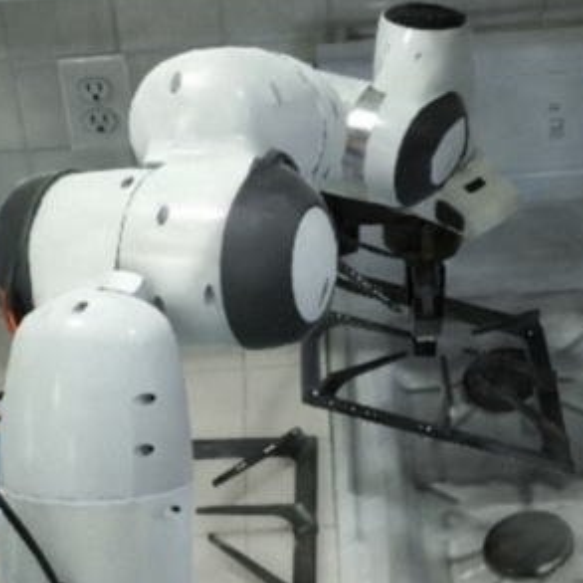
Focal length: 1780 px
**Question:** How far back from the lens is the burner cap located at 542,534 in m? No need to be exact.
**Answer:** Its depth is about 1.6 metres.

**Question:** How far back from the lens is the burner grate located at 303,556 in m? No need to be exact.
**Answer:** Its depth is about 1.6 metres.

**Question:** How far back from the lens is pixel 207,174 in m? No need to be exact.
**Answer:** Its depth is about 1.1 metres.

